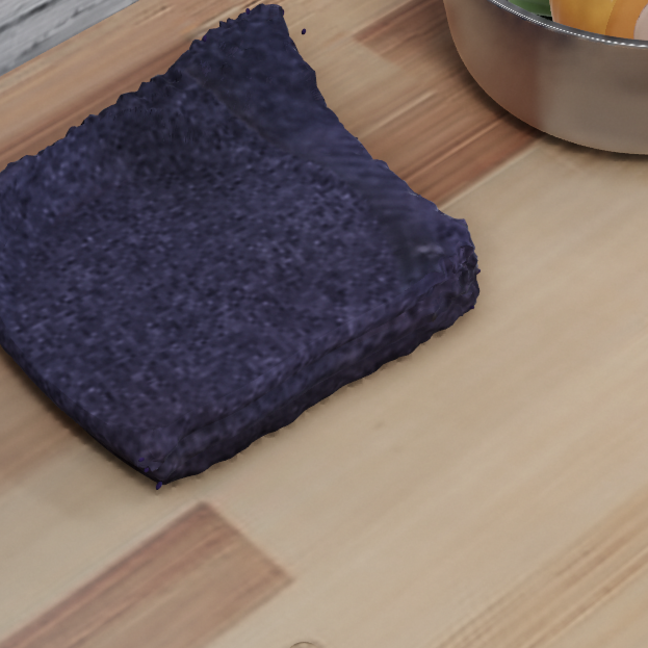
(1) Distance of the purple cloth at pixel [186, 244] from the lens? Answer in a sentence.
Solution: By my estimate, the purple cloth at pixel [186, 244] is 21.5 in from the camera.
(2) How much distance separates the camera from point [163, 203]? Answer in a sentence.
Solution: The depth of point [163, 203] is 21.9 in.
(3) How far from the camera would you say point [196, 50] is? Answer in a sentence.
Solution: The range from the camera to point [196, 50] is 22.7 in.
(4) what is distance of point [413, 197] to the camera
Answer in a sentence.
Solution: Relative to the camera, point [413, 197] sits at a depth of 21.7 in.
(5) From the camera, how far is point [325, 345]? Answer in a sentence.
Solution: Along the camera's viewing axis, point [325, 345] is 20.6 in out.
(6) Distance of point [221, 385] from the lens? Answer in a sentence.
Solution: The camera sees point [221, 385] at a depth of 20.2 in.
